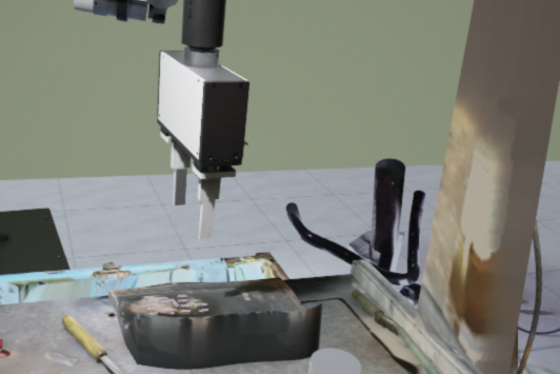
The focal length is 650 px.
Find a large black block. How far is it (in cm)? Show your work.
Pixel: (271, 328)
Endpoints: (121, 329), (321, 319)
Size in the image = √((321 - 121)² + (329 - 319)²) = 200 px
True size ≈ 20.8 cm
Distance = focal length · true size / size in the image = 650 · 20.8 / 200 = 67.6 cm
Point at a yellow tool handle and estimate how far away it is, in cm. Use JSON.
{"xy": [80, 333], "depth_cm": 67.7}
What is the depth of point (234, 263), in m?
0.925
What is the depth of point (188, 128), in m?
0.647
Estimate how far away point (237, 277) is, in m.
0.924
